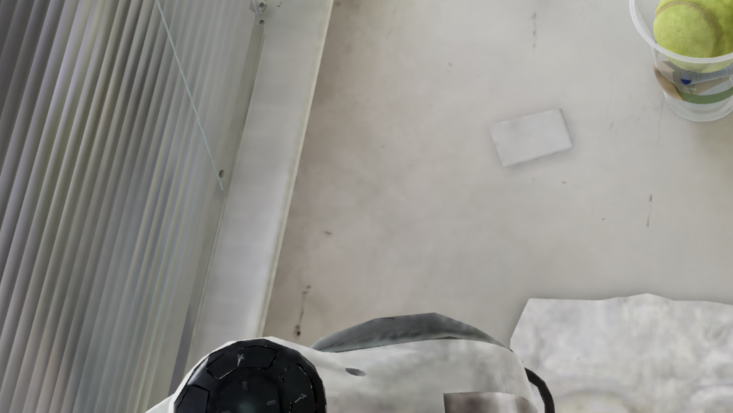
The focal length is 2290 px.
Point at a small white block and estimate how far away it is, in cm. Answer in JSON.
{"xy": [523, 142], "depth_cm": 156.7}
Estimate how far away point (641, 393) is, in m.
1.454
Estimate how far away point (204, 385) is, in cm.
102.8
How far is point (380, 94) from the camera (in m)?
1.606
